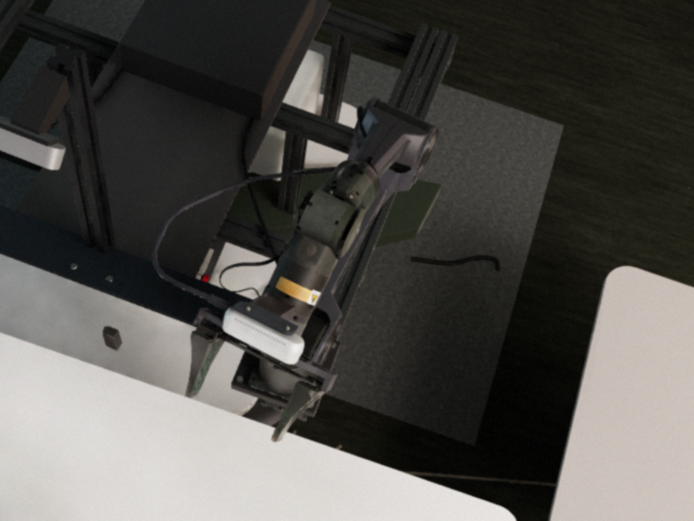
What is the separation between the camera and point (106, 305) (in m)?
1.804

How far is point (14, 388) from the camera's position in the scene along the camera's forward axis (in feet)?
4.698

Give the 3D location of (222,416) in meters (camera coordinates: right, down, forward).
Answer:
(-0.167, 0.210, 1.445)

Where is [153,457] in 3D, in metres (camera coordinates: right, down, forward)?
(-0.254, 0.258, 1.408)

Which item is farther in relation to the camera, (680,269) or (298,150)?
(680,269)

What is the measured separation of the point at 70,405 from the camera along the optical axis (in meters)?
1.429

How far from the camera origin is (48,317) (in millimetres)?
1783

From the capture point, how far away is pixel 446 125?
264.9 cm

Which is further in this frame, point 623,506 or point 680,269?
point 680,269

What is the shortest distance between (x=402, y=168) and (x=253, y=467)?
1.443 feet

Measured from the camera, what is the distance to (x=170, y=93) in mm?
1648

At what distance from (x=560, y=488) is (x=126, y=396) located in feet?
2.398

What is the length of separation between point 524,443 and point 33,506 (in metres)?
1.200

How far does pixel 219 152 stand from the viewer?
5.274 feet

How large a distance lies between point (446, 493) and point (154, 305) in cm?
46.9

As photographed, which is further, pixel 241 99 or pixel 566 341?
pixel 566 341

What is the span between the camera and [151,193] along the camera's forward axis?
1561mm

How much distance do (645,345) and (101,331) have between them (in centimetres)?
94.1

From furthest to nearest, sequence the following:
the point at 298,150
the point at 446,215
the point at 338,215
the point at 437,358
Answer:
the point at 446,215
the point at 437,358
the point at 298,150
the point at 338,215

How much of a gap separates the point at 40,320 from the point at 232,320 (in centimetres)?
80.9

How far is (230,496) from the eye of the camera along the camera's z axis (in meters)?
1.394

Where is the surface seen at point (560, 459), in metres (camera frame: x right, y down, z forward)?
(0.457, 0.426, 2.264)

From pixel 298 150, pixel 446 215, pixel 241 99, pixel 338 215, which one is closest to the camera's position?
pixel 338 215
